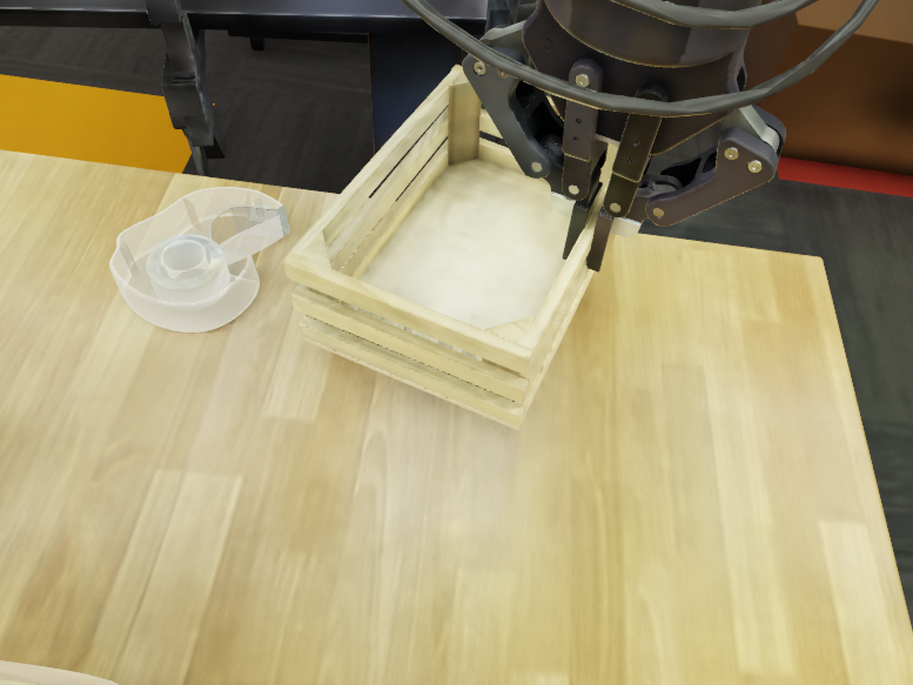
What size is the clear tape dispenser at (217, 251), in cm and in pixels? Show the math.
Real size ≈ 9.8 cm
Edge pixels: (128, 304), (286, 212)
Apparent size = √((286 - 128)² + (304 - 212)²) = 183 px
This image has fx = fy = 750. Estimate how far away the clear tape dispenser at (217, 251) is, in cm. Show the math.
Distance from the camera = focal length · real size / apparent size = 750 · 9.8 / 183 = 40.2 cm
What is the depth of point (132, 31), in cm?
162.0
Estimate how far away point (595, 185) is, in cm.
32.6
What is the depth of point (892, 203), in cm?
169.3
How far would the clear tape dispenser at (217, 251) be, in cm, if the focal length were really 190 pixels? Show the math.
Distance from the camera = focal length · real size / apparent size = 190 · 9.8 / 183 = 10.2 cm
